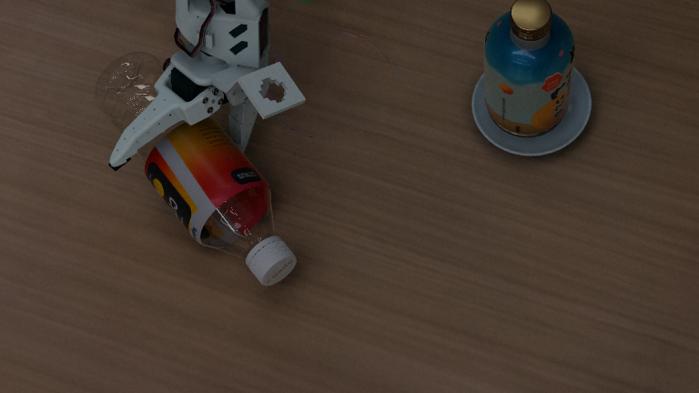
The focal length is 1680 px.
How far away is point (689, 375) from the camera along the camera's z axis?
117.0 centimetres

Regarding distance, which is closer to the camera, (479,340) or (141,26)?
(479,340)

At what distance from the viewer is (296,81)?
4.290 ft

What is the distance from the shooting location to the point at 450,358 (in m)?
1.19

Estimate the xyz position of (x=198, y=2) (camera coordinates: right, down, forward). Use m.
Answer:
(-0.106, -0.137, 1.182)

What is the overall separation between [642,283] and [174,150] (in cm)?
35.0

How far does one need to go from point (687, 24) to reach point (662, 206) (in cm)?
15.9

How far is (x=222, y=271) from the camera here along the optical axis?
124.1 cm

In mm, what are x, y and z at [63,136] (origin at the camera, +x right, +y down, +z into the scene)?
(-223, -46, 1307)

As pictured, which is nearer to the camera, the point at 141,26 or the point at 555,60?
the point at 555,60

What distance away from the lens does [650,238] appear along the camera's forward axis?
121.8 centimetres

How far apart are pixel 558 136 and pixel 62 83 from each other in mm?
393

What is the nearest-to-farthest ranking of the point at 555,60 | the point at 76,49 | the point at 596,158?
the point at 555,60 → the point at 596,158 → the point at 76,49

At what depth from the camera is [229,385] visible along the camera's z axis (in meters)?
1.20

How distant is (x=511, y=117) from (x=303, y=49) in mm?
189

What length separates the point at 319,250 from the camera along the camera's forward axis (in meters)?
1.24

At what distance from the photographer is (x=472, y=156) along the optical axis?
1.26 meters
